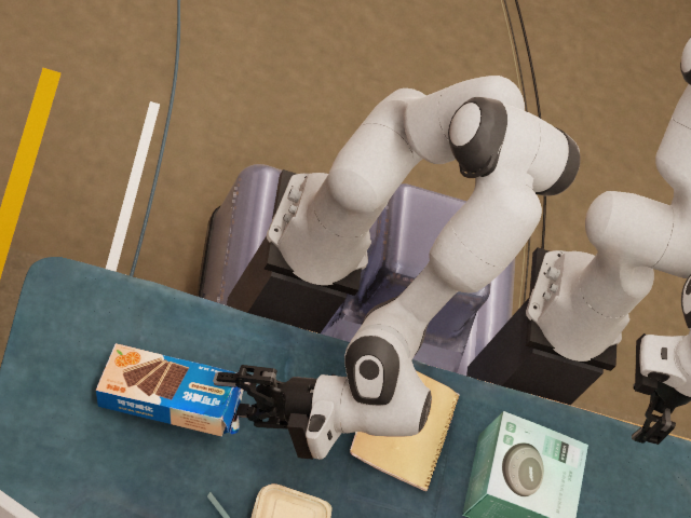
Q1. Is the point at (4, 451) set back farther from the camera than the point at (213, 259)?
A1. No.

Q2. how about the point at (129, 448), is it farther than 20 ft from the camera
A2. No.

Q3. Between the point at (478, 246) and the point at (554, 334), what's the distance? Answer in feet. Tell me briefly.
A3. A string stretched from the point at (478, 246) to the point at (554, 334) would measure 2.3 ft.

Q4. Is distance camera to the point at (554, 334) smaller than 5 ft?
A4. No.

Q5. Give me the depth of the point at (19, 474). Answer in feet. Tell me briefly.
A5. The point at (19, 474) appears at a camera distance of 10.1 ft.

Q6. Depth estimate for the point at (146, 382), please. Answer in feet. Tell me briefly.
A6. From where the picture was taken, the point at (146, 382) is about 10.4 ft away.

